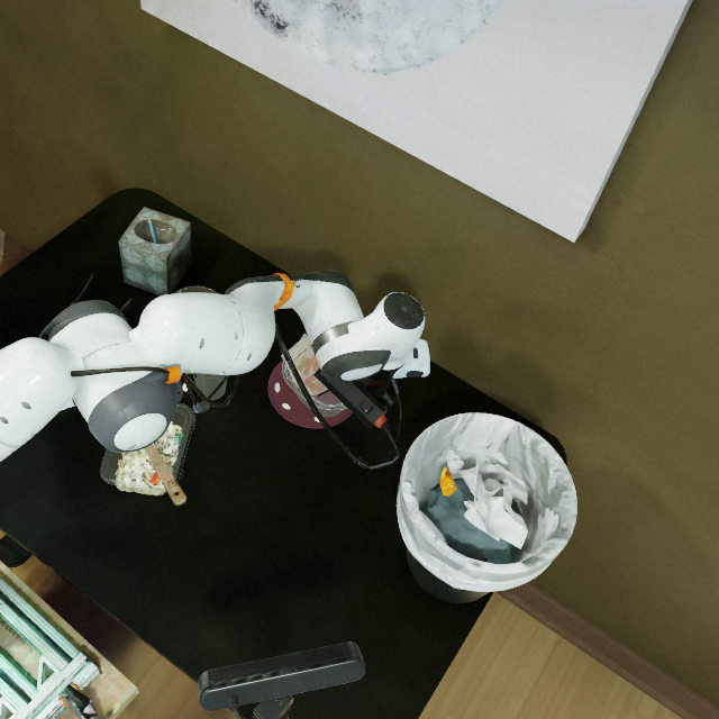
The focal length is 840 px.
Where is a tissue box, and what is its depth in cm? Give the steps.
Location: (156, 269)
Opposite edges: (142, 289), (168, 215)
Span in the image = √((168 − 142)² + (289 − 215)²) = 78 px
Physical span ≈ 17.0 cm
Distance = focal length × physical span / span in the image = 840 × 17.0 / 78 = 183.1 cm
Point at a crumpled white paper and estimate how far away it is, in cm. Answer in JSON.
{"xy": [516, 531], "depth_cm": 129.4}
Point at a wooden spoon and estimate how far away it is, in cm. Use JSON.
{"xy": [158, 466], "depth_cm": 149.1}
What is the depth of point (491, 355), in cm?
167.8
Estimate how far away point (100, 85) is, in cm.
184.7
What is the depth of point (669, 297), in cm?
133.7
